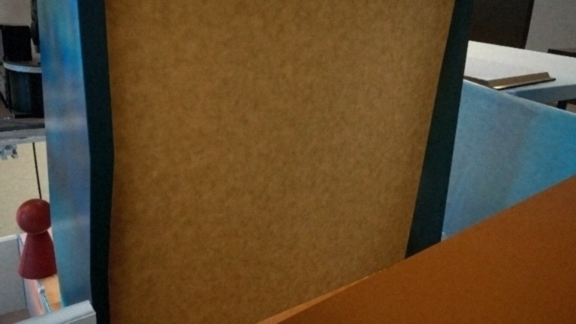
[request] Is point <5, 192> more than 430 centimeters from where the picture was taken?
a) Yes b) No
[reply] b) No
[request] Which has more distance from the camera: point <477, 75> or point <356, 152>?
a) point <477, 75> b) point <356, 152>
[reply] a) point <477, 75>
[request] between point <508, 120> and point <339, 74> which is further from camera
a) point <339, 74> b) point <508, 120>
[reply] b) point <508, 120>
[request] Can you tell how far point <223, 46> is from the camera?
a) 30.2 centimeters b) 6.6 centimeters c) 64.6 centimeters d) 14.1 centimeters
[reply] a) 30.2 centimeters
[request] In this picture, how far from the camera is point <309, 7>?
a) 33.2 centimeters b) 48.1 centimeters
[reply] a) 33.2 centimeters
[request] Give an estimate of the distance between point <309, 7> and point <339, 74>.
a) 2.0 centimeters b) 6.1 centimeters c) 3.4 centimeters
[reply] b) 6.1 centimeters
